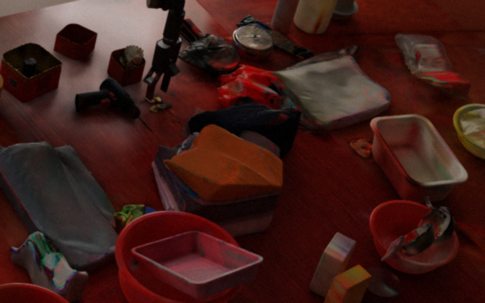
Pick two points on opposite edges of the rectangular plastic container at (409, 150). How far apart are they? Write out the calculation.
True size ≈ 31.0 cm
Endpoints: (384, 116), (444, 198)
Size in the image = √((444 − 384)² + (198 − 116)²) = 102 px
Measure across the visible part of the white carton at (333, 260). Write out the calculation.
True size ≈ 17.2 cm
Endpoints: (317, 294), (346, 236)
Size in the image = √((346 − 317)² + (294 − 236)²) = 65 px
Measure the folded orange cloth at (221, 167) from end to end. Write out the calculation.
True size ≈ 25.7 cm
Endpoints: (185, 150), (271, 191)
Size in the image = √((271 − 185)² + (191 − 150)²) = 95 px
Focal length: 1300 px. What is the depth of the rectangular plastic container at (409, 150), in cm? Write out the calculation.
Distance from the camera = focal length × true size ÷ size in the image = 1300 × 31.0 ÷ 102 = 395.1 cm
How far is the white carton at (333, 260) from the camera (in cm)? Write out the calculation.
Distance from the camera = focal length × true size ÷ size in the image = 1300 × 17.2 ÷ 65 = 344.0 cm
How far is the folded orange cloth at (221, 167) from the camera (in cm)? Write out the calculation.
Distance from the camera = focal length × true size ÷ size in the image = 1300 × 25.7 ÷ 95 = 351.7 cm
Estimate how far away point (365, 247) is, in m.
3.646
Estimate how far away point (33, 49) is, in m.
3.842
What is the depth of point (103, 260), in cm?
332.6
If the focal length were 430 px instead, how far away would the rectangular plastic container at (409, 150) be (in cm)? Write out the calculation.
Distance from the camera = focal length × true size ÷ size in the image = 430 × 31.0 ÷ 102 = 130.7 cm
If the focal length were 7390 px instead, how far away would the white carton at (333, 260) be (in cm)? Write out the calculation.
Distance from the camera = focal length × true size ÷ size in the image = 7390 × 17.2 ÷ 65 = 1955.5 cm
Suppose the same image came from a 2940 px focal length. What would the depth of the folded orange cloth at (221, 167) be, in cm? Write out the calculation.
Distance from the camera = focal length × true size ÷ size in the image = 2940 × 25.7 ÷ 95 = 795.3 cm
